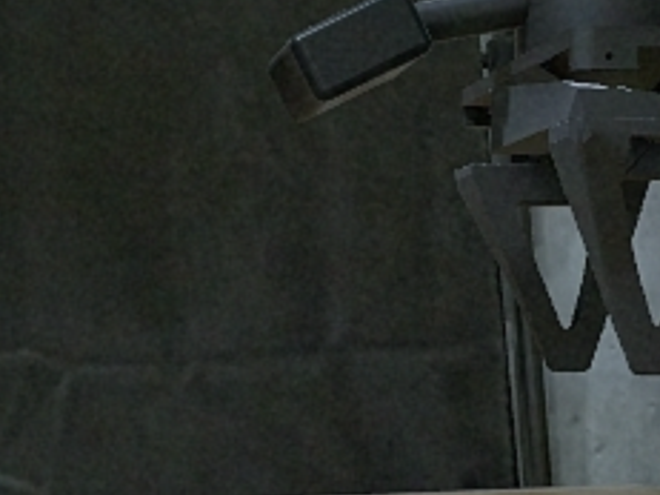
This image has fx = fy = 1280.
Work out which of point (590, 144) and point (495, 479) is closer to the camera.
Point (590, 144).
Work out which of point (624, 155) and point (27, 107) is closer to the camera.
Point (624, 155).
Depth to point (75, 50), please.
34.7 inches.
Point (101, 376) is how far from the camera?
34.0 inches.
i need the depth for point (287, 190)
37.1 inches.
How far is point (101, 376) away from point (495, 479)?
12.4 inches.
